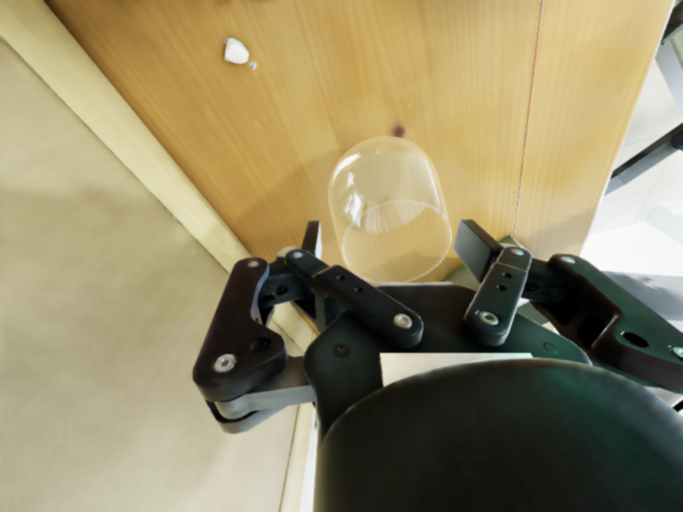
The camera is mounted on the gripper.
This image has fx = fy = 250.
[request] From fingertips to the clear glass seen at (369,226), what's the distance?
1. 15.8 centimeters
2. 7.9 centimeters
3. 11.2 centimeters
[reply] 2
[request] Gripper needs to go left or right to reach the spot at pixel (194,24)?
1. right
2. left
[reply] 2
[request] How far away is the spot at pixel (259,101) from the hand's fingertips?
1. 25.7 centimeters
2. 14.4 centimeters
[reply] 2
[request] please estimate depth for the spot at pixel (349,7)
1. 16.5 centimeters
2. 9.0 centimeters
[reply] 1
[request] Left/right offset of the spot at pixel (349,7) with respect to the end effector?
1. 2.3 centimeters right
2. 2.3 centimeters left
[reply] 2
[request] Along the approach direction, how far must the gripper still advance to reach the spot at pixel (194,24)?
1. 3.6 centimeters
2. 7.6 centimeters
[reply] 2
